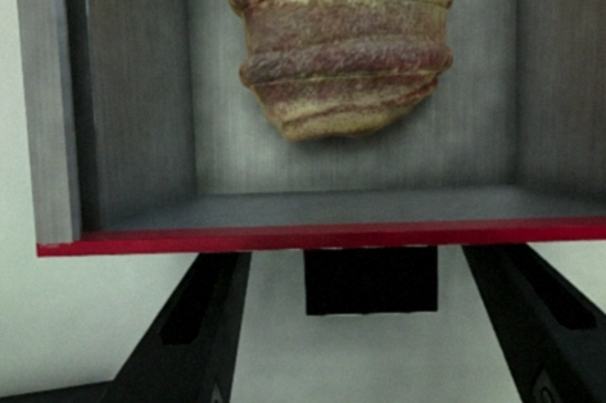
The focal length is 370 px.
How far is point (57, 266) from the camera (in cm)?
14.4
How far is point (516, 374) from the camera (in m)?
0.085
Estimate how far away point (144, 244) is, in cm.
7.0
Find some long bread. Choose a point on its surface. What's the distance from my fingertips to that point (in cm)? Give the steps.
Where the fingertips would meet: pixel (354, 214), depth ~ 12.3 cm
Long bread: pixel (348, 30), depth ~ 10.2 cm
Forward = object depth - fingertip depth = 10.2 - 12.3 = -2.1 cm
Right of the fingertips ~ -0.3 cm
Down from the fingertips ~ -5.2 cm
Straight-line distance = sqrt(forward**2 + right**2 + down**2) = sqrt((-2.1)**2 + (-0.3)**2 + (-5.2)**2) = 5.6 cm
